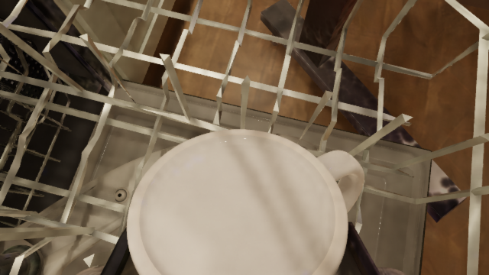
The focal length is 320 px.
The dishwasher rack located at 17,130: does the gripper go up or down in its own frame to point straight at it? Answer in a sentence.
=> It's down.
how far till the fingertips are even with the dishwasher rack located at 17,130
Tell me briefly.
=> About 30.2 centimetres.
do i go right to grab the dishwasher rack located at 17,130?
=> no
